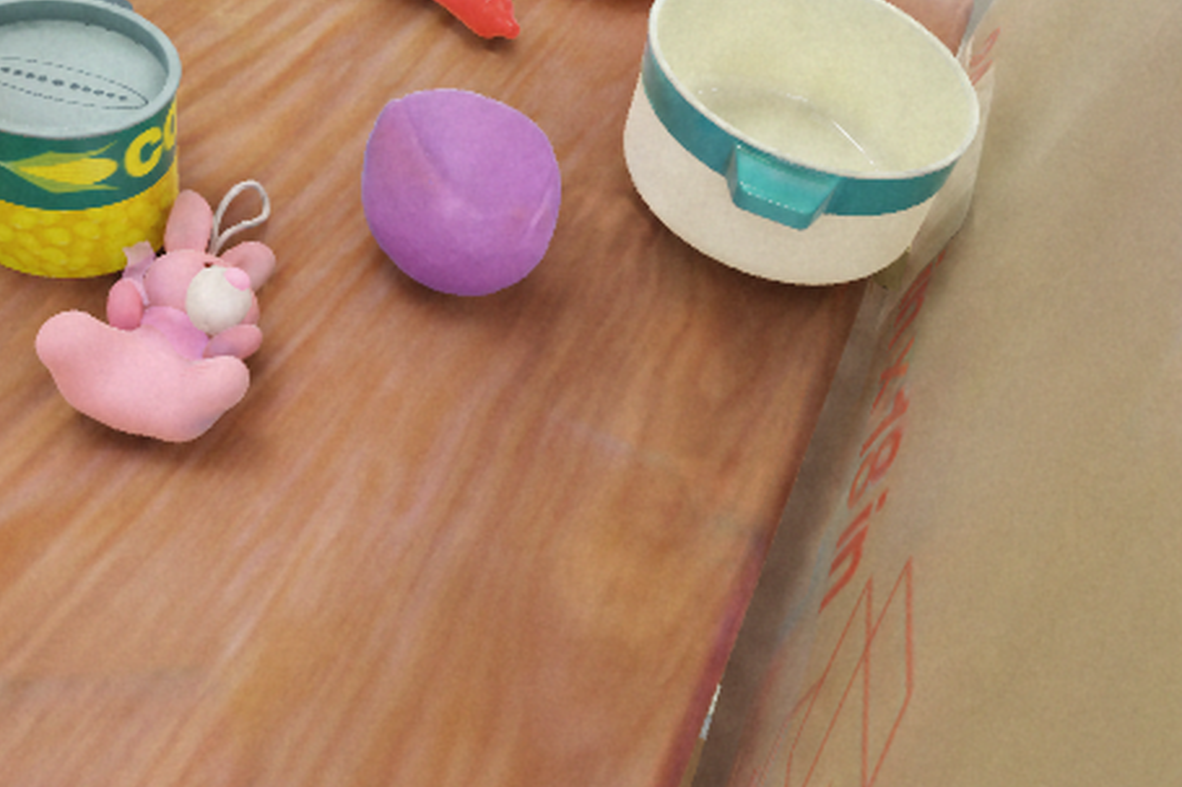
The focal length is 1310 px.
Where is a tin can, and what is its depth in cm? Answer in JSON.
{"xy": [94, 196], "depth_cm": 37.3}
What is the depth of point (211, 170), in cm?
43.9
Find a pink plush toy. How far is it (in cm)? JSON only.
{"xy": [144, 375], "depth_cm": 34.6}
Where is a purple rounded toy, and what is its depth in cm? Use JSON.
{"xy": [479, 196], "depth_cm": 39.2}
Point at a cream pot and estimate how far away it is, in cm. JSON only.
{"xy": [746, 110], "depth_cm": 54.0}
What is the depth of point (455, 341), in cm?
41.7
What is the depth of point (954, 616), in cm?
30.1
